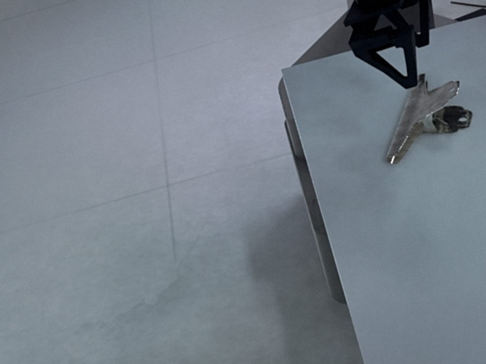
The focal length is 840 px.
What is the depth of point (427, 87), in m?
1.07
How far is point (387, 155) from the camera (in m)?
0.96
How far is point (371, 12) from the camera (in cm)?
88.0
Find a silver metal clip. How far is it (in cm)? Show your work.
Position in the image: (421, 106)
Edge pixels: (402, 113), (453, 133)
Span in the image = sqrt((453 - 402)**2 + (133 - 113)**2) = 55 px
Actual span ~ 6.9 cm
Distance = focal length * actual span / span in the image = 840 * 6.9 / 55 = 105.4 cm
